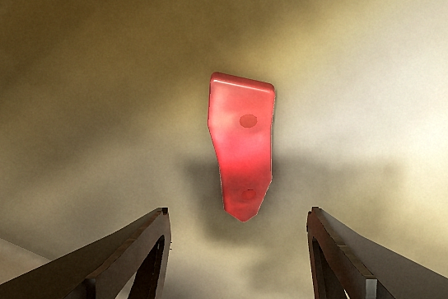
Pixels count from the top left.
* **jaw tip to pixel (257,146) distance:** 4 centimeters
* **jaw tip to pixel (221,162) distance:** 3 centimeters
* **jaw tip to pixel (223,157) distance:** 3 centimeters
